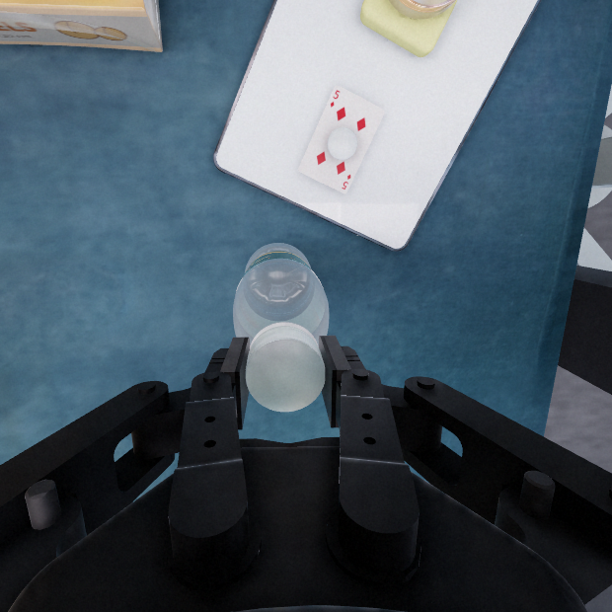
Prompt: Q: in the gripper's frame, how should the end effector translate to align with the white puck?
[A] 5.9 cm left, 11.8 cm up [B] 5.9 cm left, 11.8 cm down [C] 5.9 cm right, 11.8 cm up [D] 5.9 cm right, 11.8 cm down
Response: C

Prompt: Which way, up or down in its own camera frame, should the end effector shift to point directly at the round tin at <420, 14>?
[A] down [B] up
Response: B

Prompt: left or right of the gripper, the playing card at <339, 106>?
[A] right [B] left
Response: A

